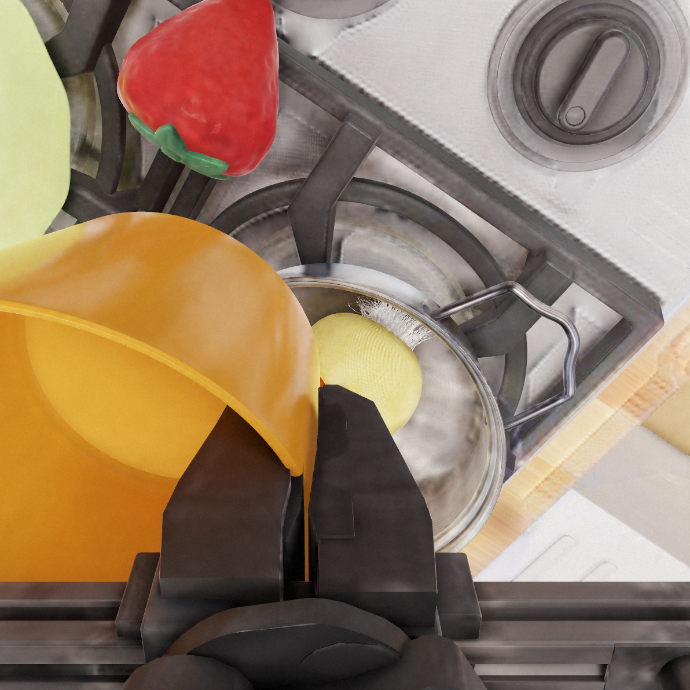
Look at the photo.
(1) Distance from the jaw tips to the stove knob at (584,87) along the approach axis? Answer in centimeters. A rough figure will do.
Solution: 8
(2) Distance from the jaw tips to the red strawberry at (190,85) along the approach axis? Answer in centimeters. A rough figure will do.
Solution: 7
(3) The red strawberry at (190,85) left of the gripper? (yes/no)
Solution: yes
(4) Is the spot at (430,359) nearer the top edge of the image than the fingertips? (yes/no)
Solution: yes
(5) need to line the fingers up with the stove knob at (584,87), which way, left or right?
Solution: right
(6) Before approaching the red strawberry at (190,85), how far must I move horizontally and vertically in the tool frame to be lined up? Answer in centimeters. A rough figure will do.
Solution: left 3, up 5
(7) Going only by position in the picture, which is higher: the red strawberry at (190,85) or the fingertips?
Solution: the red strawberry at (190,85)
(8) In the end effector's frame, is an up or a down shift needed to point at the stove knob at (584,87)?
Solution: up
